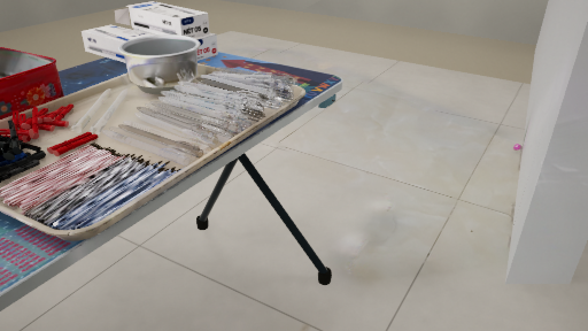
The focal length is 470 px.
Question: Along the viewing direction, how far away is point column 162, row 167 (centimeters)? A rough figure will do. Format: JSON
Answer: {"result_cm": 49}

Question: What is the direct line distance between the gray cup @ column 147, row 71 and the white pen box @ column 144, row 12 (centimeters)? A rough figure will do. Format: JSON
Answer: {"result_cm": 25}

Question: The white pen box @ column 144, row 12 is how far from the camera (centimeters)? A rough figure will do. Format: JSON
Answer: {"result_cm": 84}

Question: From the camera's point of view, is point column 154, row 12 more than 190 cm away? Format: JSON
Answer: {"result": false}

